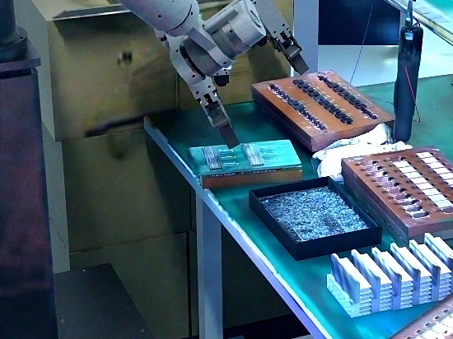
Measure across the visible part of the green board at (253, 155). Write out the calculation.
Physical size ≈ 20.0 cm
Endpoints: (188, 161), (295, 152)
Size in pixels = √((295 − 188)² + (161 − 152)²) = 107 px
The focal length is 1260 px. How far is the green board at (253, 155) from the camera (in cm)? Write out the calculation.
Distance from the camera = focal length × physical size ÷ size in pixels = 1260 × 20.0 ÷ 107 = 235.5 cm
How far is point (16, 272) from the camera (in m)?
2.188
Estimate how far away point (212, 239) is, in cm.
263.5
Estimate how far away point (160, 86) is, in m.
2.650
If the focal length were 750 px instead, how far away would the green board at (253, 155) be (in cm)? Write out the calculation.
Distance from the camera = focal length × physical size ÷ size in pixels = 750 × 20.0 ÷ 107 = 140.2 cm
